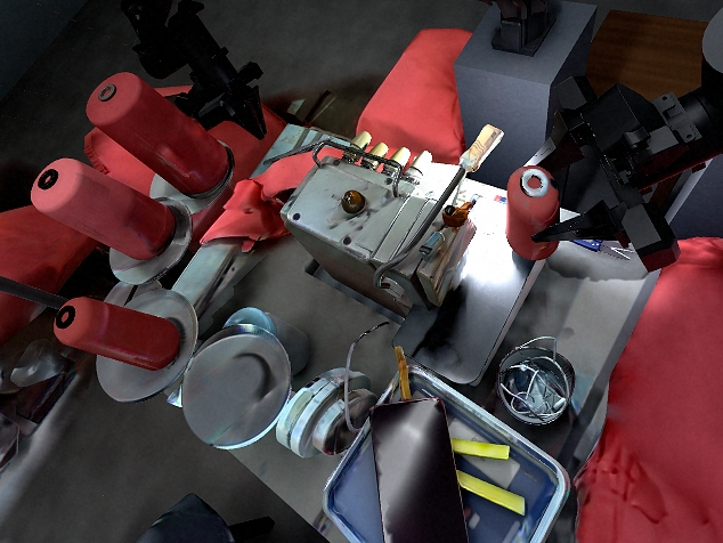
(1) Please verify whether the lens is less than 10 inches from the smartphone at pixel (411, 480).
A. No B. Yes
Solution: A. No
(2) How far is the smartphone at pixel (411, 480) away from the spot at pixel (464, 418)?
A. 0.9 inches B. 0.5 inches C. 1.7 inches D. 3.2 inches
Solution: D. 3.2 inches
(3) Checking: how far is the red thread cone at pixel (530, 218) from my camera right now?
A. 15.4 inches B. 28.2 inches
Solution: A. 15.4 inches
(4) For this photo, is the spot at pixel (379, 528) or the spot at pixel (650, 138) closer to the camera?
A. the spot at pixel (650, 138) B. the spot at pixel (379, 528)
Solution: A. the spot at pixel (650, 138)
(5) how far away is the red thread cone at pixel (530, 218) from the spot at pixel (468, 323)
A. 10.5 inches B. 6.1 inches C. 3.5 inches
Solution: B. 6.1 inches
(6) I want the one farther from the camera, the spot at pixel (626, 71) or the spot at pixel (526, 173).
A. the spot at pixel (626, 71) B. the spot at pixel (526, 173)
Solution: A. the spot at pixel (626, 71)
